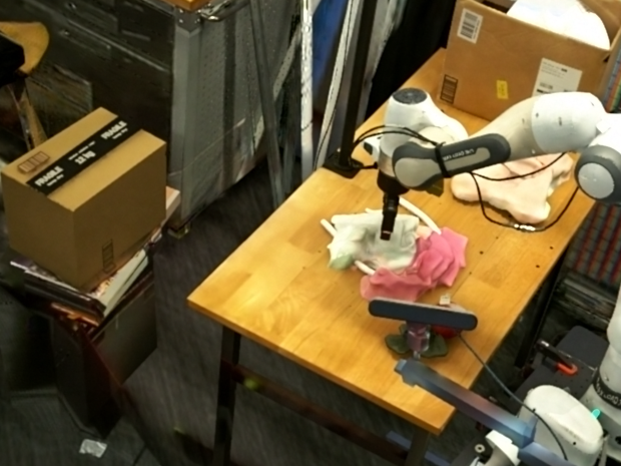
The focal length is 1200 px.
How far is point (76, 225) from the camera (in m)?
2.739
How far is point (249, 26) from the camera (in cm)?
345.9
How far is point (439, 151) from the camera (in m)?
2.249
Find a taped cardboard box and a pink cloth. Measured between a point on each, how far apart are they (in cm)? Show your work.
Taped cardboard box: pixel (90, 184), depth ≈ 276.7 cm
Pink cloth: pixel (428, 271), depth ≈ 256.7 cm
Offset across the image ≈ 80.2 cm
Depth offset = 276.7 − 256.7 = 20.0 cm
Distance = √(offset across the image² + depth offset²) = √(80.2² + 20.0²) = 82.7 cm
